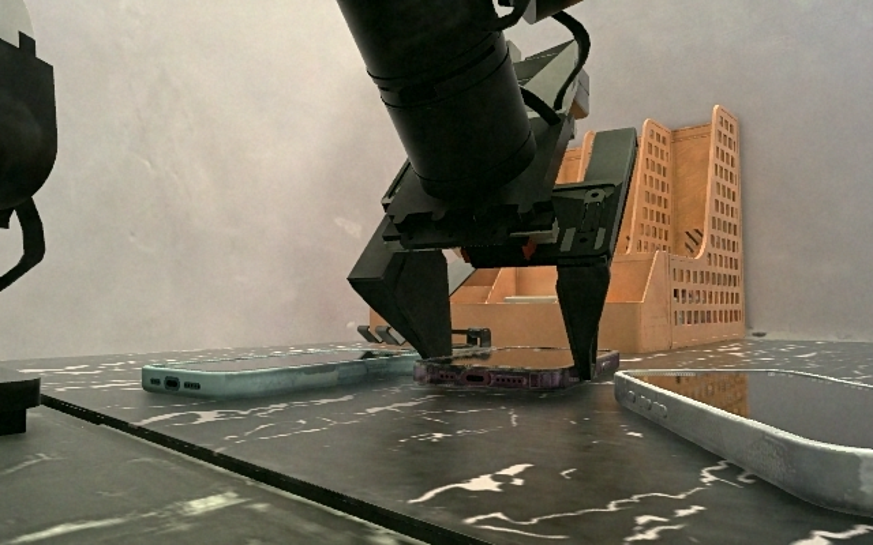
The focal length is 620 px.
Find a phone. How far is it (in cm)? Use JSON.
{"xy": [472, 372], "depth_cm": 27.8}
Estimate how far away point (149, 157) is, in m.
0.67
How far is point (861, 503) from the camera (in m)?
0.11
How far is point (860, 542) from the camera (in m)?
0.10
